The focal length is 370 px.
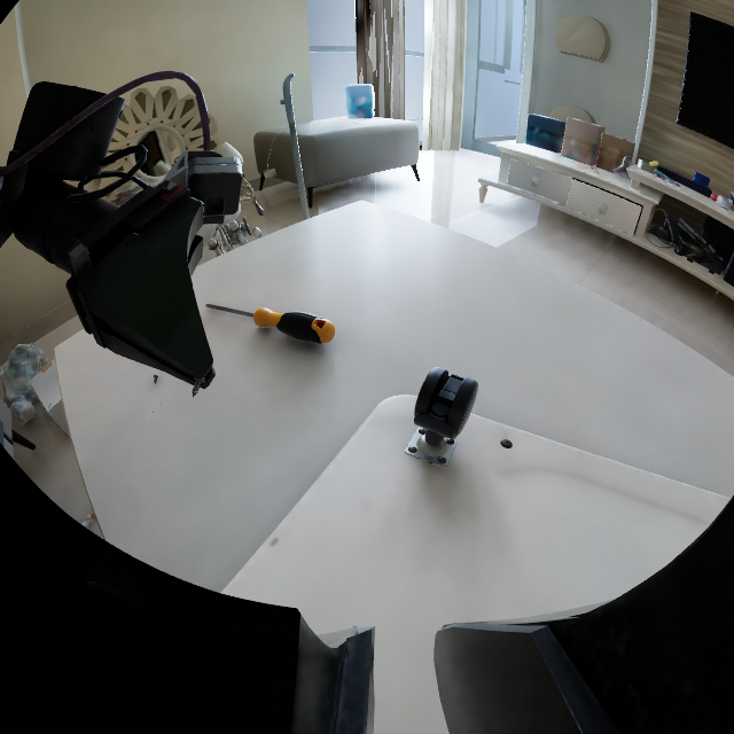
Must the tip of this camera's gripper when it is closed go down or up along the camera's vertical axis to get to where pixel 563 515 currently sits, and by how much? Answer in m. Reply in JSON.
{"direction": "down", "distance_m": 0.042}

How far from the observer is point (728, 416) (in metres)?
0.311

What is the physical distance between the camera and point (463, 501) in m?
0.226

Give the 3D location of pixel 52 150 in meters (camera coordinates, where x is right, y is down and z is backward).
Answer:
(-0.201, -0.138, -0.144)

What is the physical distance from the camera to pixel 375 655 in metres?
0.137

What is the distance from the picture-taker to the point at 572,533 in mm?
202

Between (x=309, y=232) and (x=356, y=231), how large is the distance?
88mm

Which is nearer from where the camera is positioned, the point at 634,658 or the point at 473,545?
the point at 634,658

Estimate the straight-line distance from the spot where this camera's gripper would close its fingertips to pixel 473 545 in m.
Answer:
0.144

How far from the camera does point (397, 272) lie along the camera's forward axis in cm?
53.2

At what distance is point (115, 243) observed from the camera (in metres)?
0.181

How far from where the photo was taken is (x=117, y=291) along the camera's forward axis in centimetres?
15.8

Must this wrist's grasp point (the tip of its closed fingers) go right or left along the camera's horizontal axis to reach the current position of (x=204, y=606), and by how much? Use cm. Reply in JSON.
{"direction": "left", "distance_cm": 1.7}

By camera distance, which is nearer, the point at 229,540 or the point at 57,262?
the point at 57,262

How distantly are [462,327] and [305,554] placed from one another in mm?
331

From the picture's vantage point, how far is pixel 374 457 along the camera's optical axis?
0.257 meters

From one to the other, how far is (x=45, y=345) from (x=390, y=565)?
1.681 m

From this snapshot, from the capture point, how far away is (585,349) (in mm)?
406

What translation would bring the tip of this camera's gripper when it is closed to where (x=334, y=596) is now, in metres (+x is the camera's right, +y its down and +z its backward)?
(-0.025, 0.057, -0.091)

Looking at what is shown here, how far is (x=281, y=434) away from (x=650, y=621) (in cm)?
33.3

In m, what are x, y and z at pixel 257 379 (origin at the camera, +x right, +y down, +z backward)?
(-0.117, 0.013, -0.381)

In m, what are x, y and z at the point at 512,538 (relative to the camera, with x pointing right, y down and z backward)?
(0.091, 0.107, -0.201)

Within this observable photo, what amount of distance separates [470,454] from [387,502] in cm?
8.2

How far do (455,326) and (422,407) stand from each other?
0.219 metres

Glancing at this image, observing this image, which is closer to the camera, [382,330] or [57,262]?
[57,262]

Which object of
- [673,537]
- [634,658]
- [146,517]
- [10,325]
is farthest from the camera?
[10,325]

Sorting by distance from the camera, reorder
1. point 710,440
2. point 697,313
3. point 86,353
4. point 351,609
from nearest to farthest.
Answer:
point 351,609, point 710,440, point 86,353, point 697,313
